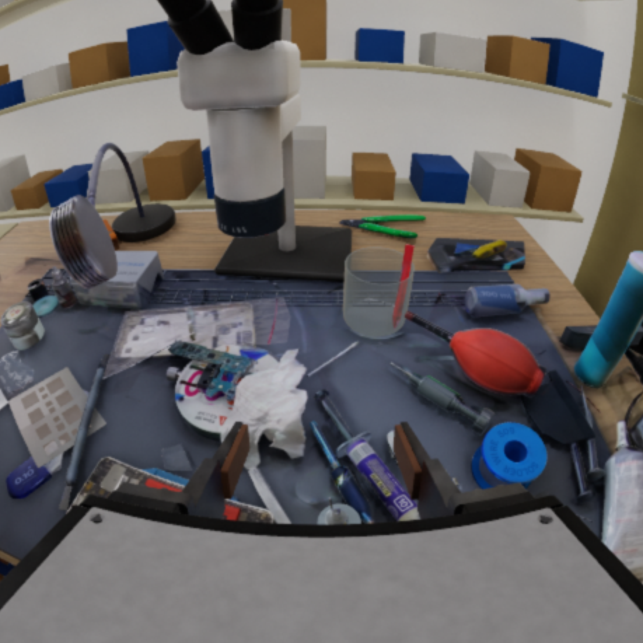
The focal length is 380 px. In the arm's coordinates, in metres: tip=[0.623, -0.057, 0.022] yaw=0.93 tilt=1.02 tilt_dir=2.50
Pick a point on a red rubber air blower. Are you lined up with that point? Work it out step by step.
Red rubber air blower: at (469, 349)
Going straight down, the gripper lands at: (321, 510)
Offset right in the image ≈ 0.135 m
Offset up in the image ≈ 0.125 m
Image right, in the arm's axes = (cos(yaw), sin(yaw)) = (cos(0.93), sin(0.93)) = (0.598, 0.802)
Image up, in the arm's axes = (-sin(yaw), cos(yaw)) = (-0.802, 0.598)
Move = offset right × image right + offset up × image up = 0.135 × (0.598, 0.802) + 0.125 × (-0.802, 0.598) = (-0.020, 0.183) m
Goal = tip + move = (0.623, -0.057) + (-0.020, 0.183) = (0.603, 0.126) m
Length of the move = √((-0.020)² + 0.183²) = 0.184 m
Lined up (within 0.02 m)? 0.184 ≥ 0.02, so no
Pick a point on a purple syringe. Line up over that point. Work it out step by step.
Purple syringe: at (387, 488)
Going straight down, the gripper lands at: (321, 510)
Offset right in the image ≈ 0.048 m
Offset up in the image ≈ 0.009 m
Image right, in the arm's axes = (cos(yaw), sin(yaw)) = (cos(0.93), sin(0.93)) = (0.598, 0.802)
Image up, in the arm's axes = (-sin(yaw), cos(yaw)) = (-0.802, 0.598)
Move = offset right × image right + offset up × image up = 0.048 × (0.598, 0.802) + 0.009 × (-0.802, 0.598) = (0.021, 0.044) m
Goal = tip + move = (0.623, -0.057) + (0.021, 0.044) = (0.644, -0.013) m
Length of the move = √(0.021² + 0.044²) = 0.049 m
Lined up before the move (within 0.02 m)? 0.049 ≥ 0.02, so no
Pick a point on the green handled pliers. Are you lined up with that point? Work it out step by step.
Green handled pliers: at (406, 234)
Going straight down, the gripper lands at: (321, 510)
Offset right in the image ≈ 0.132 m
Offset up in the image ≈ 0.404 m
Image right, in the arm's axes = (cos(yaw), sin(yaw)) = (cos(0.93), sin(0.93)) = (0.598, 0.802)
Image up, in the arm's axes = (-sin(yaw), cos(yaw)) = (-0.802, 0.598)
Move = offset right × image right + offset up × image up = 0.132 × (0.598, 0.802) + 0.404 × (-0.802, 0.598) = (-0.245, 0.347) m
Goal = tip + move = (0.623, -0.057) + (-0.245, 0.347) = (0.378, 0.290) m
Length of the move = √((-0.245)² + 0.347²) = 0.425 m
Lined up (within 0.02 m)? 0.425 ≥ 0.02, so no
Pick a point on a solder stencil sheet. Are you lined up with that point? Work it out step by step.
Solder stencil sheet: at (44, 409)
Going straight down, the gripper lands at: (321, 510)
Offset right in the image ≈ -0.274 m
Offset up in the image ≈ 0.059 m
Image right, in the arm's axes = (cos(yaw), sin(yaw)) = (cos(0.93), sin(0.93)) = (0.598, 0.802)
Image up, in the arm's axes = (-sin(yaw), cos(yaw)) = (-0.802, 0.598)
Move = offset right × image right + offset up × image up = -0.274 × (0.598, 0.802) + 0.059 × (-0.802, 0.598) = (-0.211, -0.184) m
Goal = tip + move = (0.623, -0.057) + (-0.211, -0.184) = (0.412, -0.241) m
Length of the move = √((-0.211)² + (-0.184)²) = 0.280 m
Lined up (within 0.02 m)? 0.280 ≥ 0.02, so no
